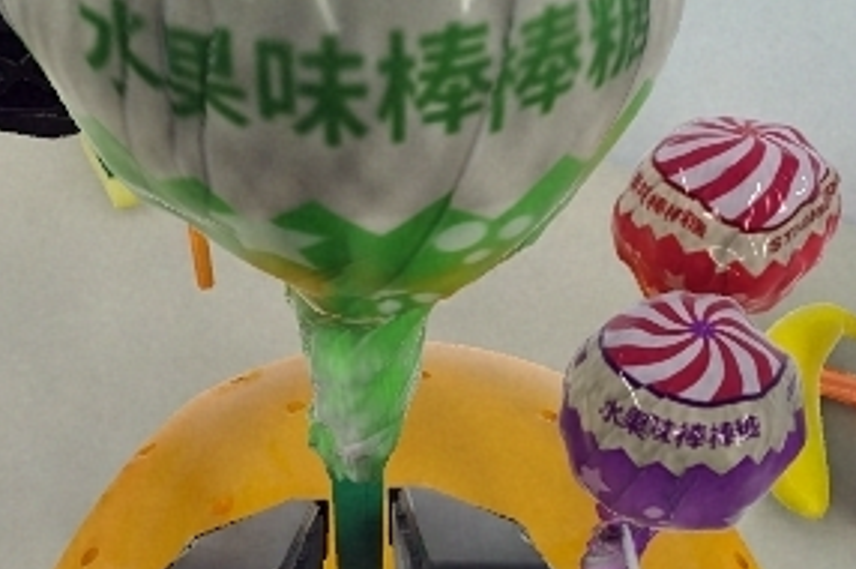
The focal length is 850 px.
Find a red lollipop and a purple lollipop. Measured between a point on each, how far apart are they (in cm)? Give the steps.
Red lollipop: at (680, 214), depth: about 10.8 cm
Purple lollipop: at (656, 378), depth: about 8.9 cm
Offset across the image: about 2.3 cm
Depth offset = 10.8 - 8.9 = 1.9 cm
Distance = sqrt(offset across the image^2 + depth offset^2) = sqrt(2.3^2 + 1.9^2) = 3.0 cm
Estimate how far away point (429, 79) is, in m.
0.025
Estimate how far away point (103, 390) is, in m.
0.497
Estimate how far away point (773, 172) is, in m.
0.105
